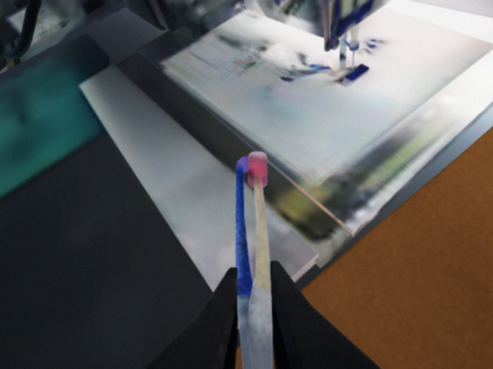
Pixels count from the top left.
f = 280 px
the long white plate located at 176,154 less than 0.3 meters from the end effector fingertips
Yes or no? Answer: yes
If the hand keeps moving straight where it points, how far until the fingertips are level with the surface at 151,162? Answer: roughly 0.212 meters
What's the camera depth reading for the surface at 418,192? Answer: roughly 0.229 meters
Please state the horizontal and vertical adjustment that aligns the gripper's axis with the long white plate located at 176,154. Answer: 0.084 meters to the left and 0.028 meters down
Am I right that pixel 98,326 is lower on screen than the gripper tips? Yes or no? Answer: yes
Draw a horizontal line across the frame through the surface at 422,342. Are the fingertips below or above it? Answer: above
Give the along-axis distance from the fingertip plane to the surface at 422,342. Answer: roughly 0.032 meters
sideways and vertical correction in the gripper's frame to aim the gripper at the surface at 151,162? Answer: 0.113 meters to the left and 0.038 meters down
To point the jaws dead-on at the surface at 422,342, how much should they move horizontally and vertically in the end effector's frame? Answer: 0.105 meters to the right and 0.084 meters down
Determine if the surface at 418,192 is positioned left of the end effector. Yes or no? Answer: no
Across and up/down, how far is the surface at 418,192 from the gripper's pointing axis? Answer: 0.135 meters to the right and 0.026 meters down
